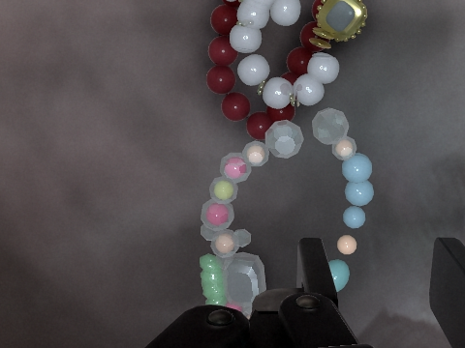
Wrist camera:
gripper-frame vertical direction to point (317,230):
down
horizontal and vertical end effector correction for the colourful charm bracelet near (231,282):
left 1.7 inches and down 1.1 inches
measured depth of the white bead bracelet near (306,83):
7.5 inches
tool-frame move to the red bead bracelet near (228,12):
left 1.7 inches, up 2.7 inches and forward 1.9 inches
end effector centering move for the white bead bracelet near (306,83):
left 0.7 inches and up 1.9 inches
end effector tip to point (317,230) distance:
2.3 inches
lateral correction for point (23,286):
left 4.9 inches
